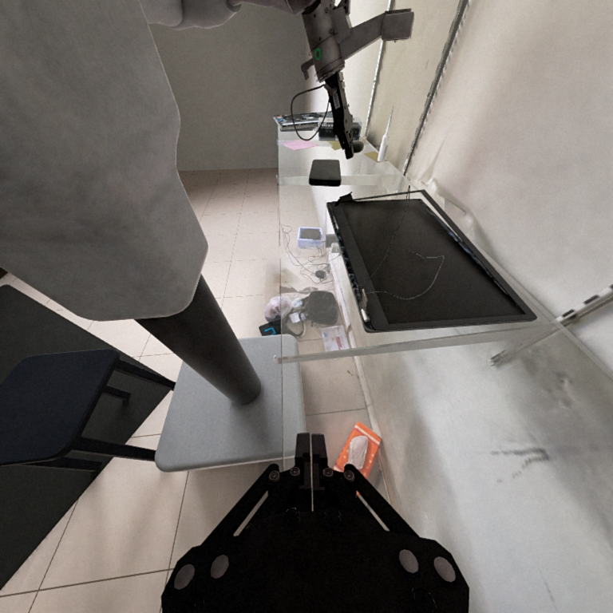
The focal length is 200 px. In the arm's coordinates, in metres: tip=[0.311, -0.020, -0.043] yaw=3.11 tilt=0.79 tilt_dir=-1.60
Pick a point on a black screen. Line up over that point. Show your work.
Black screen: at (419, 282)
Spot straight below the gripper: (309, 443)
Gap right in the image ≈ 0.160 m
Gap up in the image ≈ 0.191 m
Image right, in the arm's axes = (cos(yaw), sin(yaw)) = (cos(3.11), sin(3.11)) = (-1.000, 0.032)
Image up, in the arm's axes = (-sin(yaw), cos(yaw)) = (-0.032, -1.000)
Move = gap right × image right + gap up × image up = 0.160 × (-1.000, 0.032) + 0.191 × (-0.032, -1.000) = (-0.166, -0.186) m
Target = tip + move = (0.311, -0.020) + (-0.166, -0.186) = (0.145, -0.206) m
Length of the move = √((-0.166)² + (-0.186)²) = 0.249 m
Already lined up (within 0.02 m)? 0.249 ≥ 0.02, so no
